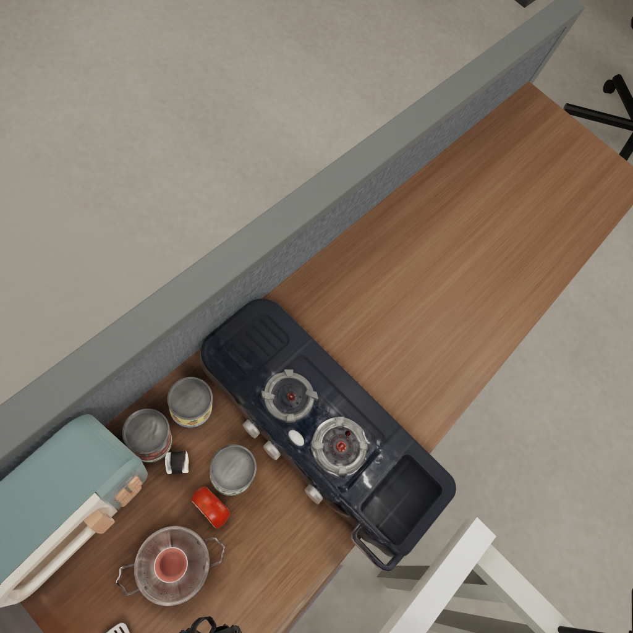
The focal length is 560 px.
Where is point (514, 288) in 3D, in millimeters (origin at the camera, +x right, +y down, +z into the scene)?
(381, -53, 1077)

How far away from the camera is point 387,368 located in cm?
96.1

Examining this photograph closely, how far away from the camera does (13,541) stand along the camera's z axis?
2.041ft

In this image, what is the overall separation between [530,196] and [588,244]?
6.04 inches

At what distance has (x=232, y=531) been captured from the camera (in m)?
0.813

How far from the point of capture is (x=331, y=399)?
87.6cm

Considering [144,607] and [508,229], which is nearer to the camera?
[144,607]

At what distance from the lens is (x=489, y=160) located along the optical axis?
3.935 feet

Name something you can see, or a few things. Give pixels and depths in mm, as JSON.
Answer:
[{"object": "silver metal colander", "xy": [151, 593], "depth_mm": 740}, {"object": "pink tumbler", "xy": [175, 564], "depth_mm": 777}, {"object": "dark blue stove", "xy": [352, 460], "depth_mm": 839}]

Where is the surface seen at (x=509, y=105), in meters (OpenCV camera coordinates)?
(0.441, -0.482, 1.280)

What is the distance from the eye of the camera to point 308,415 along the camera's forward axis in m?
0.859

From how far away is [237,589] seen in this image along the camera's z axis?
2.573ft

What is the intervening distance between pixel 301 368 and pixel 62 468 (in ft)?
1.213

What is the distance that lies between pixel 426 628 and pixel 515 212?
0.791m

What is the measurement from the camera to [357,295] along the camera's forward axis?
3.307 feet

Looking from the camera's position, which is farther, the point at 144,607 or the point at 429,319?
the point at 429,319

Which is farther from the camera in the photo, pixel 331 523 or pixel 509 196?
pixel 509 196

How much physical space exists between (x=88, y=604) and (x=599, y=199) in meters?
1.209
